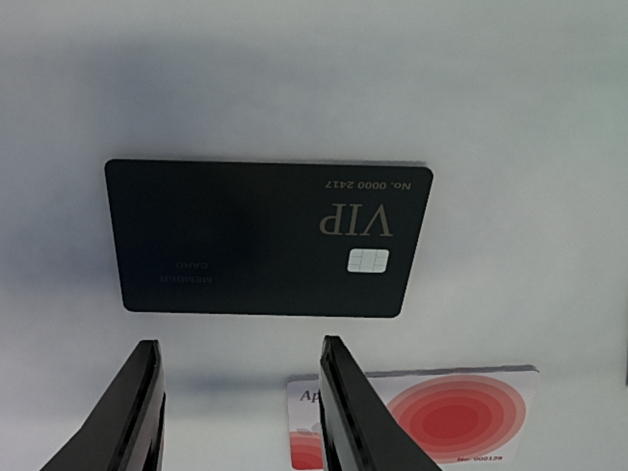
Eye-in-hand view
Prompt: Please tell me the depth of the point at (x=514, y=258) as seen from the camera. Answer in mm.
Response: 177 millimeters

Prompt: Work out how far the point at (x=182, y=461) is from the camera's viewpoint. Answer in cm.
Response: 22.9 centimeters

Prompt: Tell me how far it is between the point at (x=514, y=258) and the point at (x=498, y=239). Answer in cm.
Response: 1.0 centimeters

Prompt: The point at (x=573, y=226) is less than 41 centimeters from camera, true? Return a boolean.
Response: true

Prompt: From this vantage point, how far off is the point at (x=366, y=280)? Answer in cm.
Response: 17.4 centimeters

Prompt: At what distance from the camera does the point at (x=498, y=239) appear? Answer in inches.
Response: 6.8 inches

